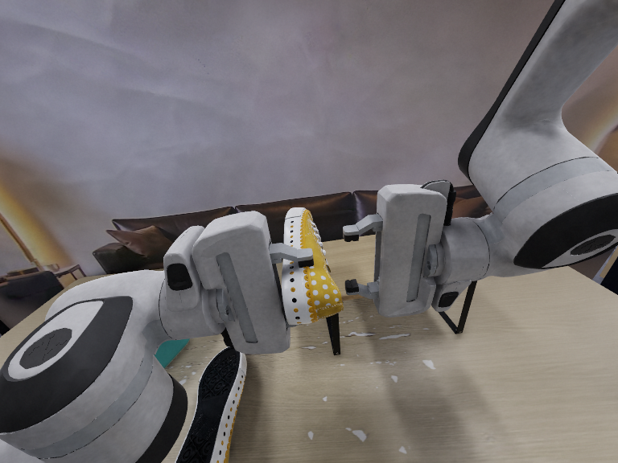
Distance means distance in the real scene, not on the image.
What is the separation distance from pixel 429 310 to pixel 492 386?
180mm

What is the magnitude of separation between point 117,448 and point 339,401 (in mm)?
331

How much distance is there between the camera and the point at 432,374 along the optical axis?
1.438ft

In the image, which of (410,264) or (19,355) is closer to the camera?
(19,355)

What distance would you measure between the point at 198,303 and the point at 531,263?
1.186 feet

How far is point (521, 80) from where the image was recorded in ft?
0.719

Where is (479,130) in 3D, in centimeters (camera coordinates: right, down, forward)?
(20.7, -12.2, 27.9)

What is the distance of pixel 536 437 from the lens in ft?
1.135

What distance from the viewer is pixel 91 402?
0.575 feet

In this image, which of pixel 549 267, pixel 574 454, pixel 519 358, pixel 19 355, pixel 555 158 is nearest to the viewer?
pixel 19 355

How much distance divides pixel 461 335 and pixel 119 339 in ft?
1.957

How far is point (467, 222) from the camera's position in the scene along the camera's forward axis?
0.974ft

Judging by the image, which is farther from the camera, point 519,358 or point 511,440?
point 519,358

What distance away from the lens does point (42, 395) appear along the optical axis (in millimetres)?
162

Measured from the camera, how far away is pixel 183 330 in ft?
0.818

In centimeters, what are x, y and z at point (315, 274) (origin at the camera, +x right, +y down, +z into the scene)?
(0.7, 4.7, 25.3)

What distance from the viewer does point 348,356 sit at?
0.487 metres
